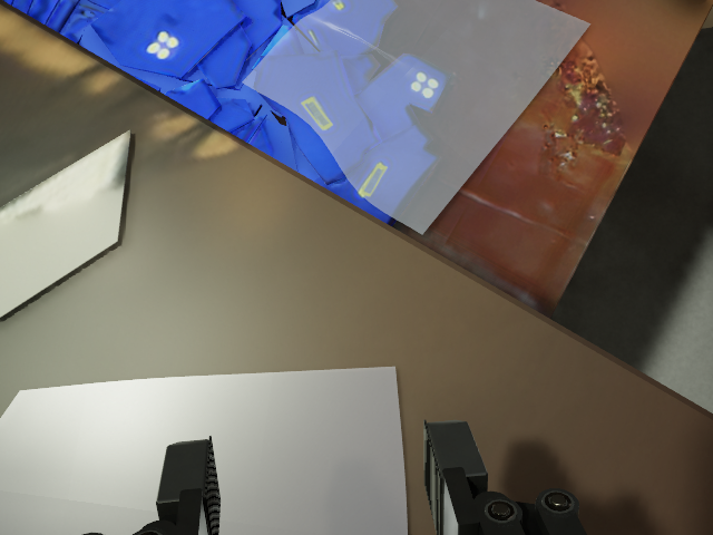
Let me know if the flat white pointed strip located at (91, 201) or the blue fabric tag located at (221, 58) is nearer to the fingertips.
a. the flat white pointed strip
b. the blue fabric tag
a
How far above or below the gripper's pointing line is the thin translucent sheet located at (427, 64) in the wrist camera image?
0.3 centimeters up
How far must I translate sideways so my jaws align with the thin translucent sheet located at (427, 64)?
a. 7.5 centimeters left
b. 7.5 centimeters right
b
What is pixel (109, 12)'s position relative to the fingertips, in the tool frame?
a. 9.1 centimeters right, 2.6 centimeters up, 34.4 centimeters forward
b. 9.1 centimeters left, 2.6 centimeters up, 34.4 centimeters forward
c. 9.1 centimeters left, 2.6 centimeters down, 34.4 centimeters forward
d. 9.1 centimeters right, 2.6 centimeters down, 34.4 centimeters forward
b
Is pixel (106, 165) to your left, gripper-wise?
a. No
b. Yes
b
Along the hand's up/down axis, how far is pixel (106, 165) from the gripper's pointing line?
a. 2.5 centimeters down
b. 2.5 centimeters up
b
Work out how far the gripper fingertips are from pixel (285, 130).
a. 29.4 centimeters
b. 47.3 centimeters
a
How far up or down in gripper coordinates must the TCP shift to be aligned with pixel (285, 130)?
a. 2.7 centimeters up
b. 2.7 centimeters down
b
